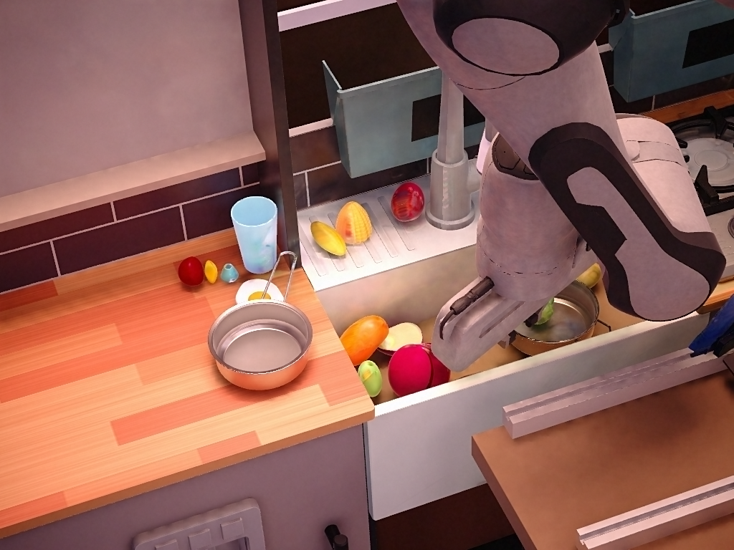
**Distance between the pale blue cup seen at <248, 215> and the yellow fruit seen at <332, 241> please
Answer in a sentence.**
distance from the pale blue cup seen at <248, 215> to the yellow fruit seen at <332, 241> is roughly 0.3 ft

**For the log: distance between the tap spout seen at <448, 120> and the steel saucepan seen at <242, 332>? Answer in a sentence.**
Between the tap spout seen at <448, 120> and the steel saucepan seen at <242, 332>, the distance is 0.9 ft.

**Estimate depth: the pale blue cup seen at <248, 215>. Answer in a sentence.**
From the viewpoint of this photo, the pale blue cup seen at <248, 215> is 4.9 ft away.

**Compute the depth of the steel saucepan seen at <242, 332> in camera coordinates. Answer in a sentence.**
The steel saucepan seen at <242, 332> has a depth from the camera of 4.7 ft.

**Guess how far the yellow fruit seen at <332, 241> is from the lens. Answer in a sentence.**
The camera's distance to the yellow fruit seen at <332, 241> comes out to 4.9 ft.

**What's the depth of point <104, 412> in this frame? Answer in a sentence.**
The photo places point <104, 412> at a depth of 4.5 ft.

